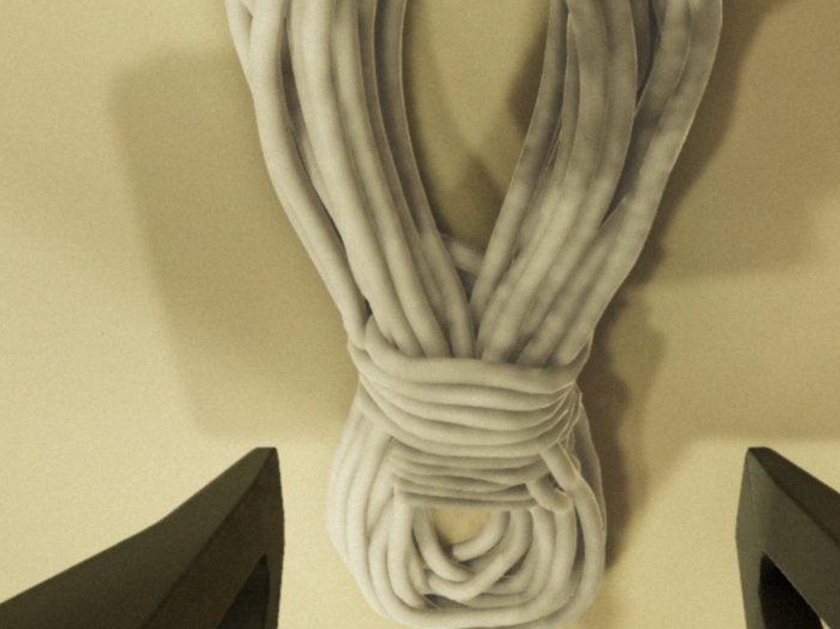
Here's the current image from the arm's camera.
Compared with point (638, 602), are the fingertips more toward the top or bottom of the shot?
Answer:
The fingertips are nearer the top of the shot than point (638, 602).
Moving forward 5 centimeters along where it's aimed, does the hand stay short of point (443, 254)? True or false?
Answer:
false
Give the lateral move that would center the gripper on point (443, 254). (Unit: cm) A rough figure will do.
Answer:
That's 1 centimeter left.
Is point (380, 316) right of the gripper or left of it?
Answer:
Looks like left.
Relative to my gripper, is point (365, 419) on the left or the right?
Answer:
My answer: left.
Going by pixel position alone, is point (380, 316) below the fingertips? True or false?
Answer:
False.
